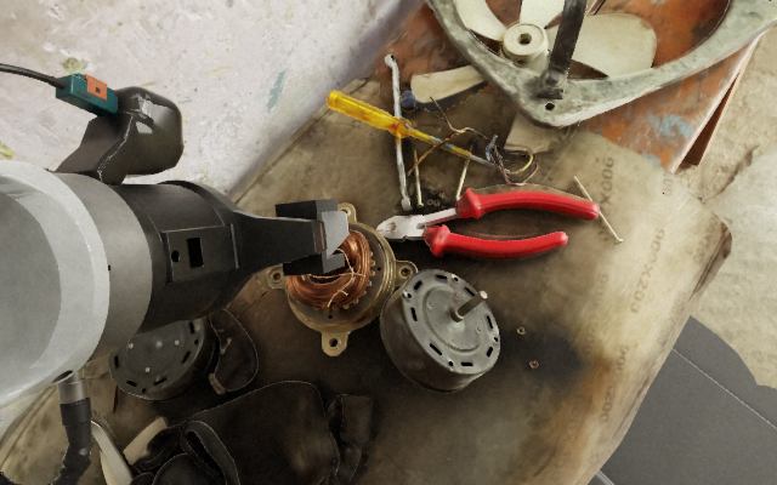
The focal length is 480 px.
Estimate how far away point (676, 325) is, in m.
0.45
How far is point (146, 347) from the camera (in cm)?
43.9
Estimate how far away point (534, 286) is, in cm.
41.4
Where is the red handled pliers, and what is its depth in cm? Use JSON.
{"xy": [549, 201], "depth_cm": 41.5}
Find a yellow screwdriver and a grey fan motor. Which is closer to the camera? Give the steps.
Yellow screwdriver: at (404, 126), depth ~ 47.2 cm
Grey fan motor: at (444, 343), depth ~ 34.6 cm
Depths: 34.6 < 47.2
Answer: grey fan motor
